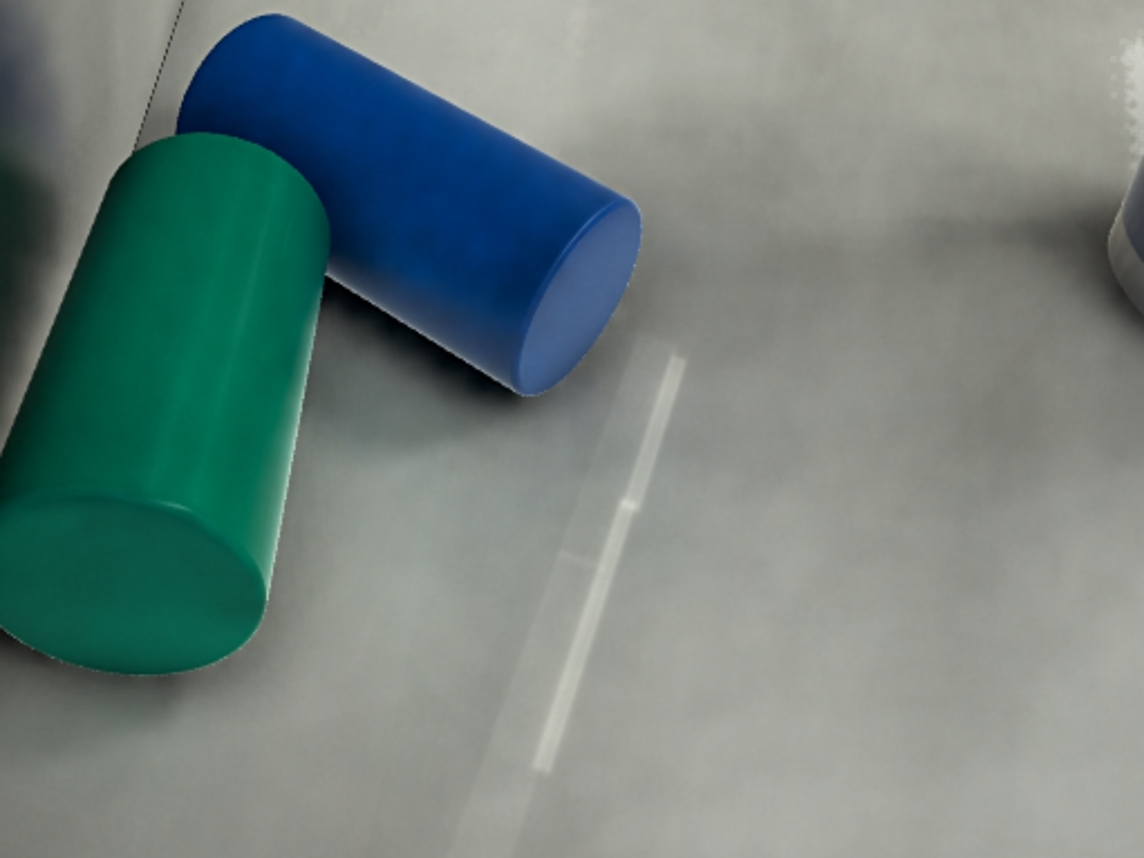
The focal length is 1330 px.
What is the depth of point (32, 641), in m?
0.14
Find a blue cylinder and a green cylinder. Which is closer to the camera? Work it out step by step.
Blue cylinder: at (444, 184), depth: about 16.7 cm
Green cylinder: at (66, 549), depth: about 12.5 cm
Comparison: 12.5 < 16.7
Closer: green cylinder
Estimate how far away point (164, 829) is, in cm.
12.9
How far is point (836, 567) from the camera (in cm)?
16.8
